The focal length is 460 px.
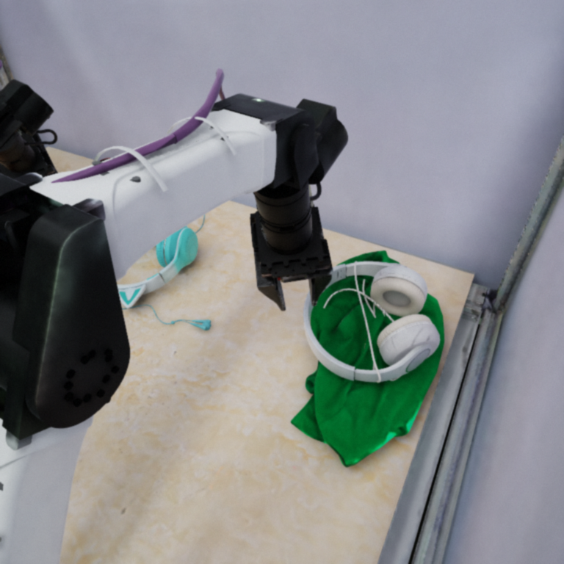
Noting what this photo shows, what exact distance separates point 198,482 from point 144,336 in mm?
265

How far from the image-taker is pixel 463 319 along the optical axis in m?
0.839

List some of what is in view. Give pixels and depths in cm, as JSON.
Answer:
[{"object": "light blue cat ear headphones", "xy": [185, 246], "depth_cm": 82.5}, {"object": "white headphones", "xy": [402, 355], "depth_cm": 61.6}]

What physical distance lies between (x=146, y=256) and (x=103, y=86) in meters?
0.411

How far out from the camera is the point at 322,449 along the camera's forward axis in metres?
0.607

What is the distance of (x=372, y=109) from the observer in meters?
0.757

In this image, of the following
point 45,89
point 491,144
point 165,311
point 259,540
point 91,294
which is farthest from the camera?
point 45,89

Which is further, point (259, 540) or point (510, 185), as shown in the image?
point (510, 185)

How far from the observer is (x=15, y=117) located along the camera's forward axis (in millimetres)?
746

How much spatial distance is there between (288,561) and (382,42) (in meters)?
0.701

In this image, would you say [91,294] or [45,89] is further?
[45,89]

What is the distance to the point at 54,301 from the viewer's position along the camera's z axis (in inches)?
8.86

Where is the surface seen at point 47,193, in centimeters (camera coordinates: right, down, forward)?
(-12.9, -4.9, 25.5)

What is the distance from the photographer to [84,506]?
21.94 inches

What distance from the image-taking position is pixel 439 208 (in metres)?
0.810

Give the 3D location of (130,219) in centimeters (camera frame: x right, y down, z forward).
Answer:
(-8.9, -3.6, 27.1)

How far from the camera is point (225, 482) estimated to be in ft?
1.892

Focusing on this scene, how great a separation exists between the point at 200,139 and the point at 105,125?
877 millimetres
